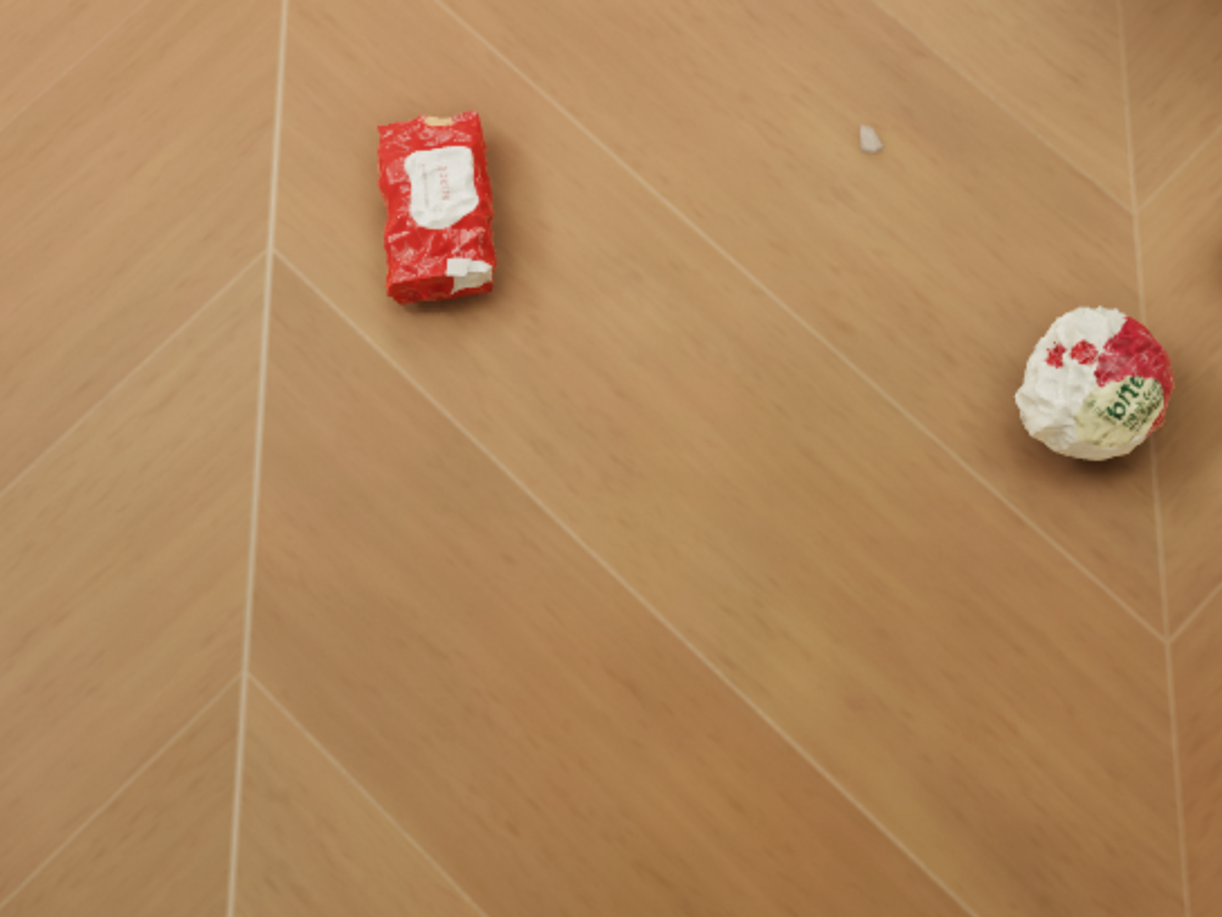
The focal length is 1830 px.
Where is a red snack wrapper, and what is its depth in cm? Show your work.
Location: (432, 194)
Edge pixels: (430, 117), (442, 298)
Size in pixels = √((442 − 430)² + (298 − 117)²) = 181 px
Physical size ≈ 8.6 cm
Distance from the camera = focal length × physical size ÷ size in pixels = 1830 × 8.6 ÷ 181 = 87.0 cm
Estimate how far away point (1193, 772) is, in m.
0.772
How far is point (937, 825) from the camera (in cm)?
77.1
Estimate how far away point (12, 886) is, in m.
0.781
